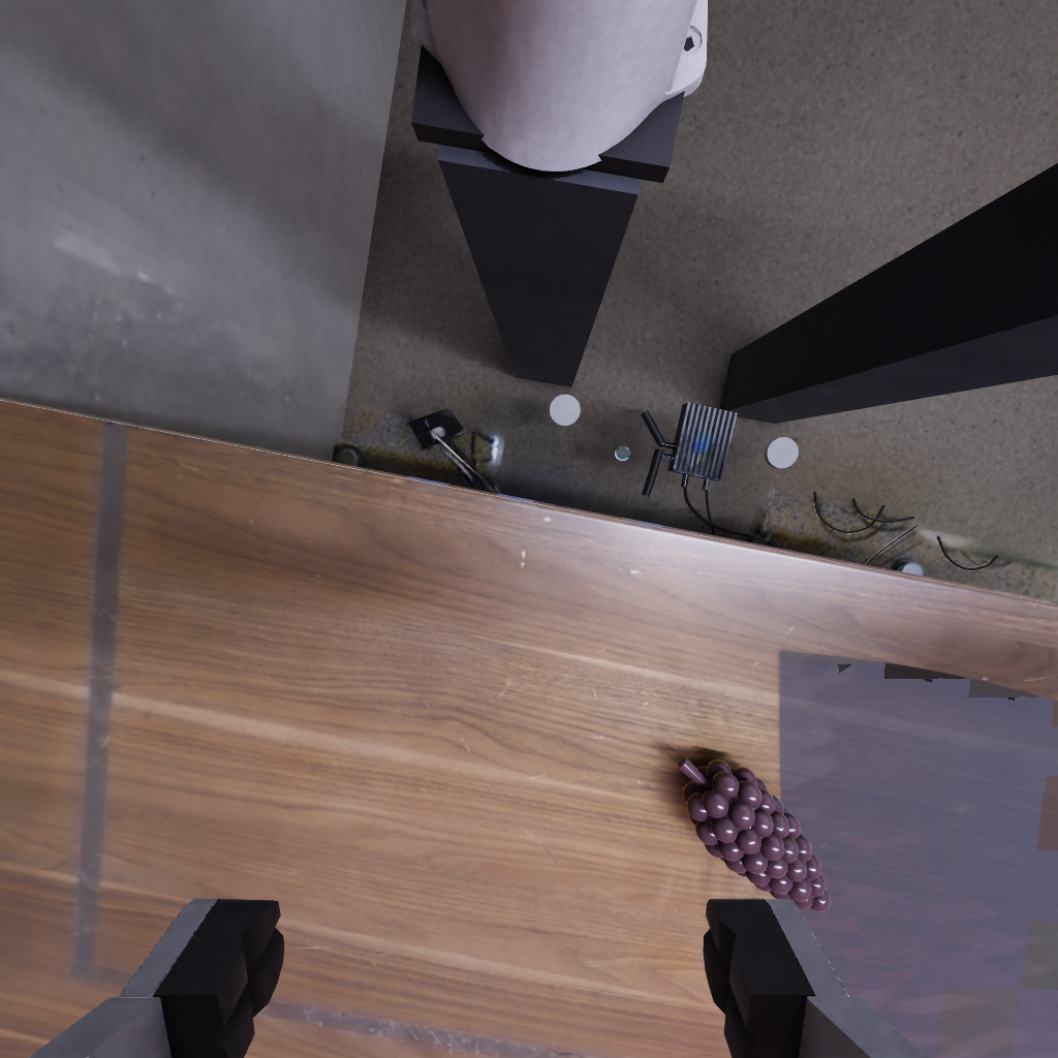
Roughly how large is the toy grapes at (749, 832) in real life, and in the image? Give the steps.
Physical size ≈ 14.3 cm
Edge pixels: (680, 758), (824, 911)
Size in pixels = √((824 − 680)² + (911 − 758)²) = 210 px
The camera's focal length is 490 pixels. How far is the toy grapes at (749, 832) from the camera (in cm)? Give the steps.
Distance = focal length × physical size / size in pixels = 490 × 14.3 / 210 = 33.4 cm
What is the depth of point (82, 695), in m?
0.398
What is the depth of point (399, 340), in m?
1.194
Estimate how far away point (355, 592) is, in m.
0.379
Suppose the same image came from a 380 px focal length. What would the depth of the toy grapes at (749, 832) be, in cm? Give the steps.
Distance = focal length × physical size / size in pixels = 380 × 14.3 / 210 = 25.9 cm
